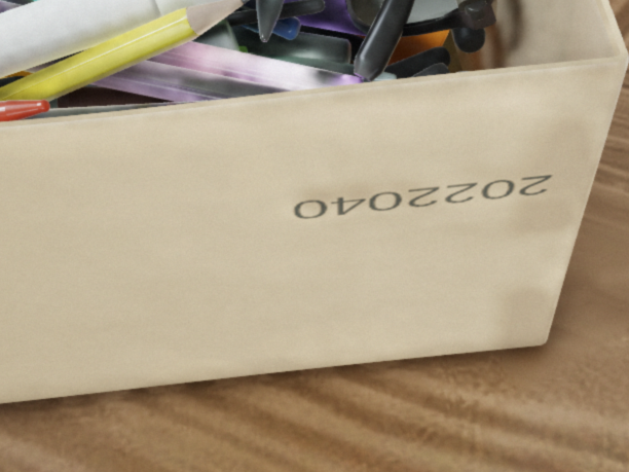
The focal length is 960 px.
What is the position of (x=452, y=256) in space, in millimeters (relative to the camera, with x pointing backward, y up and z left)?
(-213, -5, -31)

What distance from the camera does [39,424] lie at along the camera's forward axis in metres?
0.25

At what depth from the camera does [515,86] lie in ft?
0.55

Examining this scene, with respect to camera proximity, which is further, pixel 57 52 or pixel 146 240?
pixel 57 52

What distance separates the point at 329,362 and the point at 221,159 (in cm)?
9.2

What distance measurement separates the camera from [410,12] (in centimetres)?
23.7

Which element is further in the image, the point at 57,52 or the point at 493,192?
the point at 57,52

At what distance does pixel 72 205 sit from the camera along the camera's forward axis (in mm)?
183

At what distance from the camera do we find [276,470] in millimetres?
241

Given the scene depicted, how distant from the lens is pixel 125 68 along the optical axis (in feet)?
0.77

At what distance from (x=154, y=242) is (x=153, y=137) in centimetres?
3.4

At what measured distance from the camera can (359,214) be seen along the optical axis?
0.641 ft

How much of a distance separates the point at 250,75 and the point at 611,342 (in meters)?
0.12

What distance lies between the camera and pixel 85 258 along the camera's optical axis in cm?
19.8

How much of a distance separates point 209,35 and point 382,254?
0.254ft

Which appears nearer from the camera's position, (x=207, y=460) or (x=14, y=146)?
(x=14, y=146)

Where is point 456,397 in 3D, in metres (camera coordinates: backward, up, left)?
(-0.250, -0.042, -0.037)
